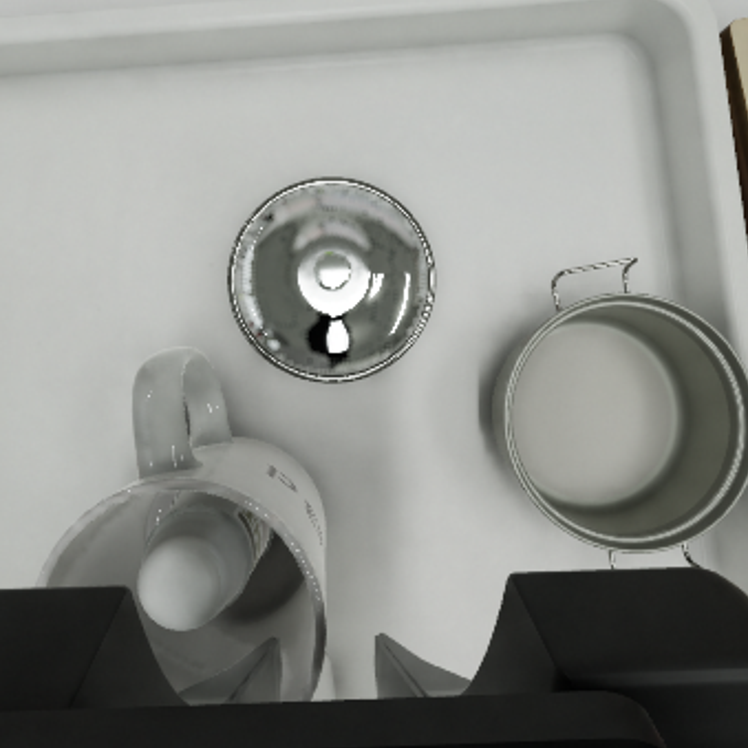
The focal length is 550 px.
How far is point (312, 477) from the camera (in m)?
0.244
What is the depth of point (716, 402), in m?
0.227
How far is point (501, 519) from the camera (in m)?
0.243
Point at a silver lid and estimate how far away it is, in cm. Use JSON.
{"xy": [367, 305], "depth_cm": 24.0}
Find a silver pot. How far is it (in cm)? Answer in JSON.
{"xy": [663, 468], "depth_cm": 24.5}
